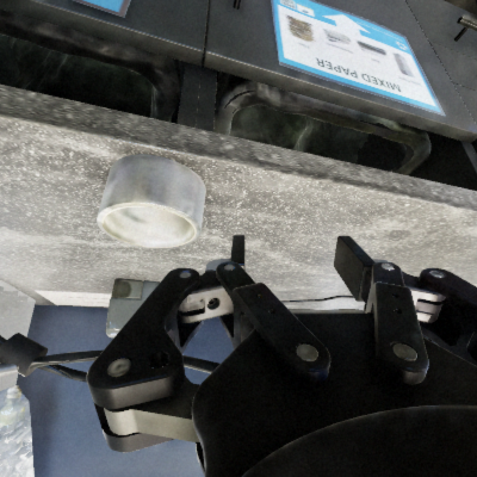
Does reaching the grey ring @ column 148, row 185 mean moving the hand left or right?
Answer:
left
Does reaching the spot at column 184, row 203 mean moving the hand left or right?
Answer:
left
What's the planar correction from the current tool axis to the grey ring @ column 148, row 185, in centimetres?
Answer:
left by 10.4 / up by 2.5
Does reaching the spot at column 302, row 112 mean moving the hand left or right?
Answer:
right
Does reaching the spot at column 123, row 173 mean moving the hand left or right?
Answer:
left
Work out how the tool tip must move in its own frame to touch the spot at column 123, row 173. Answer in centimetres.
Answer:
left by 12.6 / up by 3.3 / forward by 7.4
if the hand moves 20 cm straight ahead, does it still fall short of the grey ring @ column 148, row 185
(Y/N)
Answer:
N
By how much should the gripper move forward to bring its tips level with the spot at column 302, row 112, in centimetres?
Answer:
30.8
